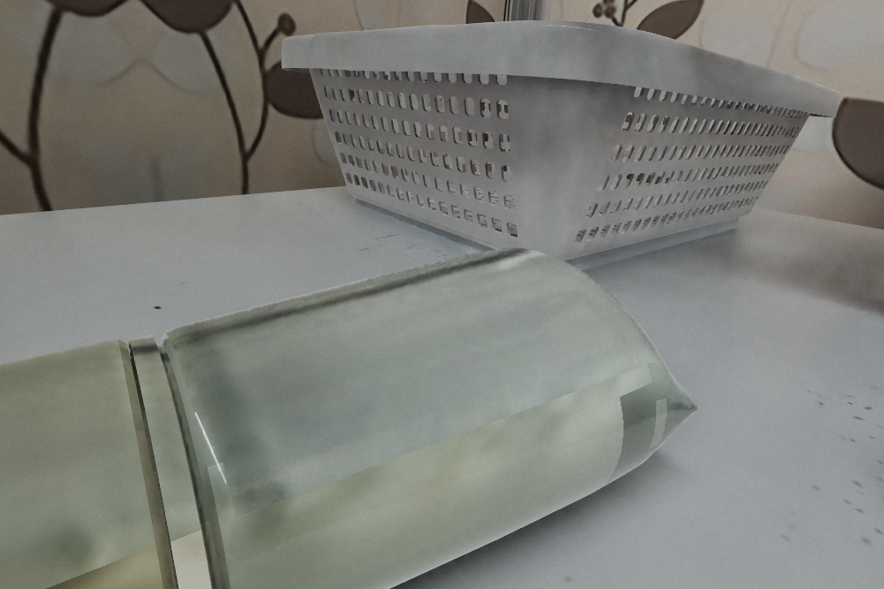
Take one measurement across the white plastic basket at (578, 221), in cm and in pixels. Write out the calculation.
Actual size ≈ 32.3 cm
Edges: (320, 108), (775, 172)
Apparent size = √((775 − 320)² + (172 − 108)²) = 459 px
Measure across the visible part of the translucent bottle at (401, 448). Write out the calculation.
Actual size ≈ 4.3 cm
Edges: (328, 288), (452, 559)
Apparent size = √((452 − 328)² + (559 − 288)²) = 298 px
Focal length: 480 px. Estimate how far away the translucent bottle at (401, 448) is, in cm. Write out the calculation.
Depth = focal length × actual size ÷ apparent size = 480 × 4.3 ÷ 298 = 6.9 cm
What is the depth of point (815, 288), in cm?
26.2
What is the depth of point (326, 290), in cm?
8.2
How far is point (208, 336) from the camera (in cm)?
6.3
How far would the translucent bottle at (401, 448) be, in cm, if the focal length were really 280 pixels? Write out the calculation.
Depth = focal length × actual size ÷ apparent size = 280 × 4.3 ÷ 298 = 4.0 cm
